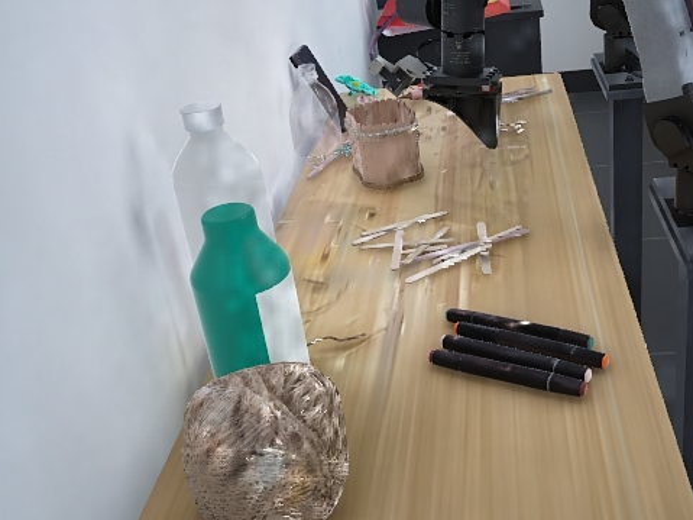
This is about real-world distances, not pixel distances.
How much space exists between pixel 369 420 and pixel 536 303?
233 millimetres

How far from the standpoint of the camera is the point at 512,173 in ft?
3.878

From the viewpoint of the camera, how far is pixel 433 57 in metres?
2.282

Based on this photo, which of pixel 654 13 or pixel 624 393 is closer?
pixel 624 393

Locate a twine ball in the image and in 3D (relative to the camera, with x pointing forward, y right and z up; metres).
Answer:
(269, 471), at (0.573, -0.049, -0.137)

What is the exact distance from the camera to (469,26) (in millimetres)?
1109

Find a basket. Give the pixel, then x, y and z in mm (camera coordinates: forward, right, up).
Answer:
(400,161), at (1183, 73, 133)

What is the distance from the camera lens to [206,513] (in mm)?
592

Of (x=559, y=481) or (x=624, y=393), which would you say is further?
(x=624, y=393)

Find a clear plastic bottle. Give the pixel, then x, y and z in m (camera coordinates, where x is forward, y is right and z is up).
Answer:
[311,106], at (1.326, -0.052, 0.231)

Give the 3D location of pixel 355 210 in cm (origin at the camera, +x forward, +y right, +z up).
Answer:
(114.4, 1.2, 6.4)

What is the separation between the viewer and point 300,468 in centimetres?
57.9

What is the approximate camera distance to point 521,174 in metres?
1.173

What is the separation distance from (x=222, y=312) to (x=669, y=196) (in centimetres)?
58.4

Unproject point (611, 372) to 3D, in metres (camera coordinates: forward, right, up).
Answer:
(0.748, 0.231, -0.099)

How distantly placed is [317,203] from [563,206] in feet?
1.081

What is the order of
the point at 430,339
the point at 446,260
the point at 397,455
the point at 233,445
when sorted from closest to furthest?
the point at 233,445, the point at 397,455, the point at 430,339, the point at 446,260

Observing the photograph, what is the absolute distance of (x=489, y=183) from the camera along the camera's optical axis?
45.75 inches

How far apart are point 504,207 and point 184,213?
1.459 feet

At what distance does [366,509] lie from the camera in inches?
25.53
